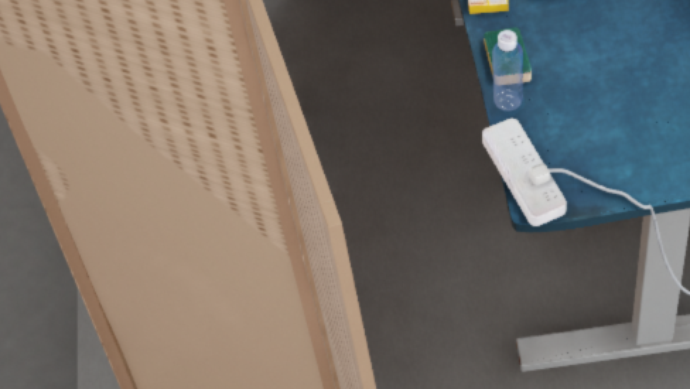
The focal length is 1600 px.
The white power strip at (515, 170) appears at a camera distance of 2.7 m.
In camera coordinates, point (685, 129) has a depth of 2.8 m.
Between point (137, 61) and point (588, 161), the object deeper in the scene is point (588, 161).
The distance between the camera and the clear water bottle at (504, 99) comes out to 2.8 m.
